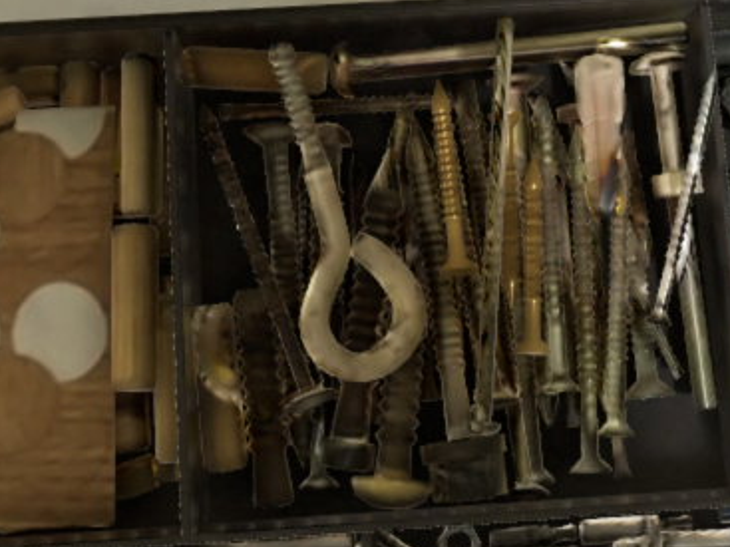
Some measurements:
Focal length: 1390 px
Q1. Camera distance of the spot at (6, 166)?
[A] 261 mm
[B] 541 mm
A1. A

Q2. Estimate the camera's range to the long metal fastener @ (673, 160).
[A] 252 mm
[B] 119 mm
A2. A

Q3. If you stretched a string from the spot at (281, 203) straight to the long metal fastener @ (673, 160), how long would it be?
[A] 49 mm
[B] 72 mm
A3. B

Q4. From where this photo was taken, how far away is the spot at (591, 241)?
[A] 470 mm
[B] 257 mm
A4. B

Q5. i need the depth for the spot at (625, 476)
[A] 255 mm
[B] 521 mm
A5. A

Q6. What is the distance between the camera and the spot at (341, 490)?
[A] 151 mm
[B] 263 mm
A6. B

